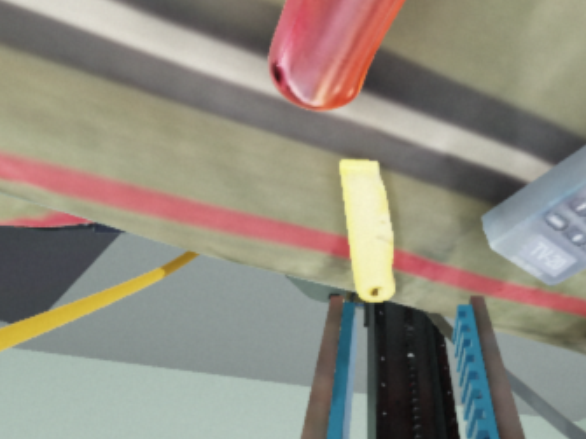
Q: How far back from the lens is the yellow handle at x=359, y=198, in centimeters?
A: I'd estimate 13.2 cm.
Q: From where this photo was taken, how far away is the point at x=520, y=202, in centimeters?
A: It's about 11.4 cm away.
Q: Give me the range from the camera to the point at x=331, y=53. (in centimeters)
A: 7.4 cm from the camera.
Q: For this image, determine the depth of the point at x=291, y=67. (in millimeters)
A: 79 mm.
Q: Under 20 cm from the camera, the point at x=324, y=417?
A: yes
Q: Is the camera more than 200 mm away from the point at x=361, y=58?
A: no
